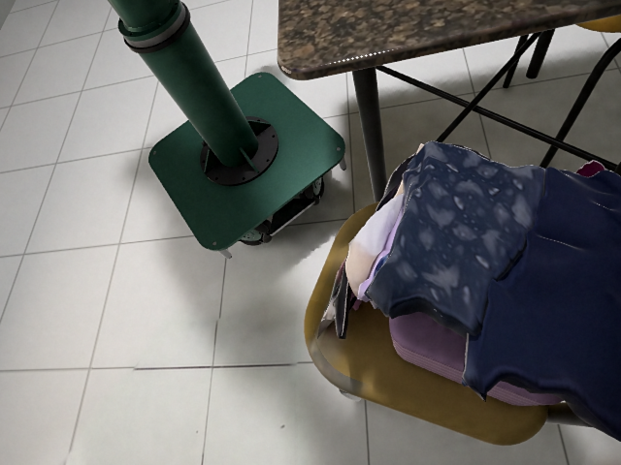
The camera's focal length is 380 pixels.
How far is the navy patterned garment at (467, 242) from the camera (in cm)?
34.9
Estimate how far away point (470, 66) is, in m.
1.377
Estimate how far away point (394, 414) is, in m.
0.963
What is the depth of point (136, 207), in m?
1.473
